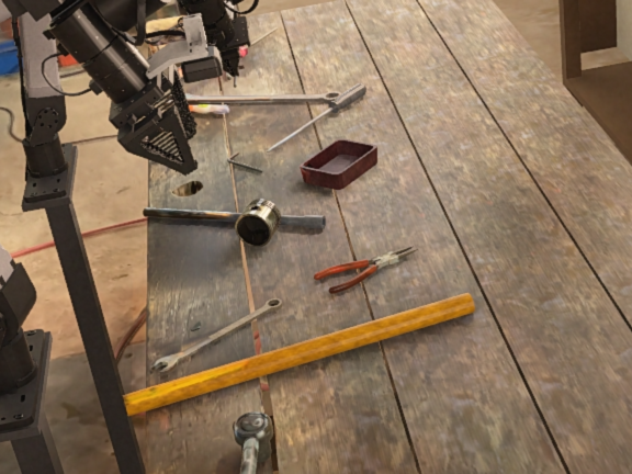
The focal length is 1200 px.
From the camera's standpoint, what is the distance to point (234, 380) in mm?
1416

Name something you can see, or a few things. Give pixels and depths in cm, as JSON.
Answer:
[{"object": "long steel bar", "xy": [188, 215], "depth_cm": 181.2}, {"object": "long yellow bar", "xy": [176, 394], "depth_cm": 140.1}, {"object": "red handled circlip pliers", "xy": [381, 258], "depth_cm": 162.1}, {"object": "thin steel screwdriver", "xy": [350, 97], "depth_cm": 210.5}, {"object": "metal piston", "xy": [251, 229], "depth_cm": 174.2}, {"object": "silver ratchet", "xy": [254, 431], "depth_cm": 127.8}]

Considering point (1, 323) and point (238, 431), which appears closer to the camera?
point (238, 431)

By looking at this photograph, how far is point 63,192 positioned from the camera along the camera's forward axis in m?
1.955

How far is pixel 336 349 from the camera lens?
144.2cm

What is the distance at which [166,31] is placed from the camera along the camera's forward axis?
135.0cm

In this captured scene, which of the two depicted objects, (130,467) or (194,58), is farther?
(130,467)

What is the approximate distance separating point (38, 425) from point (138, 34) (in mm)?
504

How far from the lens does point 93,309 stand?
2.154m

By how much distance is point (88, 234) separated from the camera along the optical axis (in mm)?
3575

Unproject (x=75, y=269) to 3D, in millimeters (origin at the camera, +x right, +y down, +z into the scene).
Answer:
(-426, 57, 2111)

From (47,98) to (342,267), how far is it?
2.091 ft

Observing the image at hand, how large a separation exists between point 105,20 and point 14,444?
59.6 cm

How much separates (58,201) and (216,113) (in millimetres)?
363

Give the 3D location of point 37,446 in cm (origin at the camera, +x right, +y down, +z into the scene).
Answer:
(-35.5, 26.7, 152.5)

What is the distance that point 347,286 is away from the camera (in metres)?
1.577

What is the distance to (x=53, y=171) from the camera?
6.582 ft
